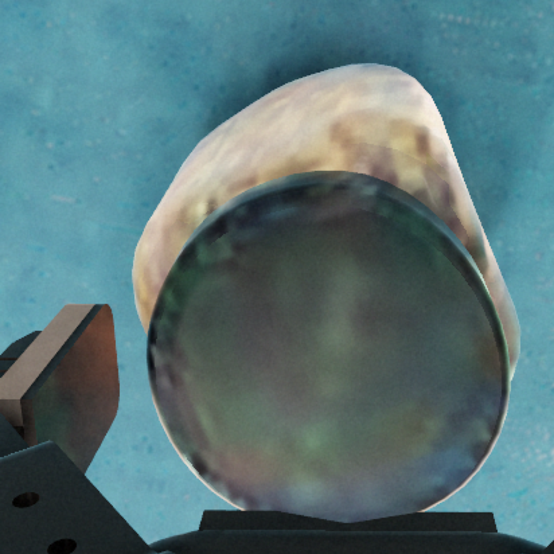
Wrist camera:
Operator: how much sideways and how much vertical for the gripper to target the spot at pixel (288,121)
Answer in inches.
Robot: left: 0.6; up: 1.3
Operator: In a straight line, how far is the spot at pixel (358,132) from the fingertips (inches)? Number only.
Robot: 1.5
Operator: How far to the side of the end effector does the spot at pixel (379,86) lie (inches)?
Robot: right: 0.2
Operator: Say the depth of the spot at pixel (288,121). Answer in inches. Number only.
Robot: 7.1
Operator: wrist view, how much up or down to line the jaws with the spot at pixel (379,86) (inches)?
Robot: up: 1.6
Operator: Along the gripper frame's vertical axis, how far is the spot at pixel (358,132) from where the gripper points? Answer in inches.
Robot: up: 1.4
